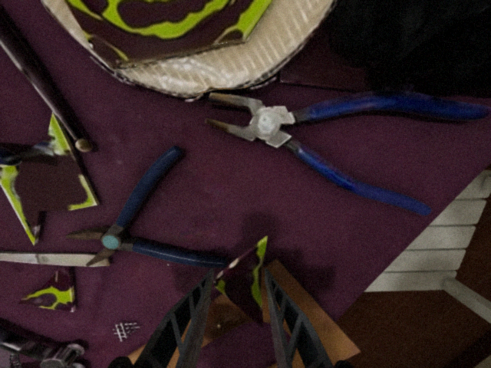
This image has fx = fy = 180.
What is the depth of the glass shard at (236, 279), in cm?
12.8
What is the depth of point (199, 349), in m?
0.091
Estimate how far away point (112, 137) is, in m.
0.137
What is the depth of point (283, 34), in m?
0.107
